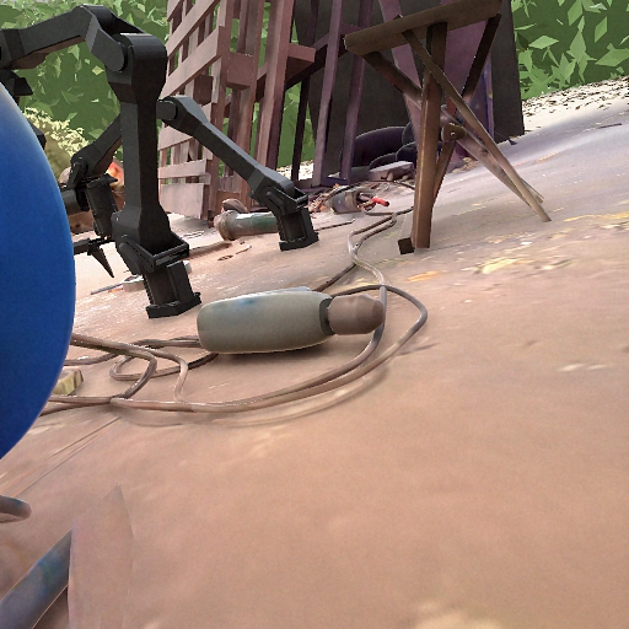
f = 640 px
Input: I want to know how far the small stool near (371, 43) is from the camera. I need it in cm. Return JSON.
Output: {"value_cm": 93.8}
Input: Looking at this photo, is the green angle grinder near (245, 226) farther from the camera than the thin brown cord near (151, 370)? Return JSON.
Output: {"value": true}
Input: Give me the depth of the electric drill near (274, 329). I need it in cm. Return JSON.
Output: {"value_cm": 61.7}
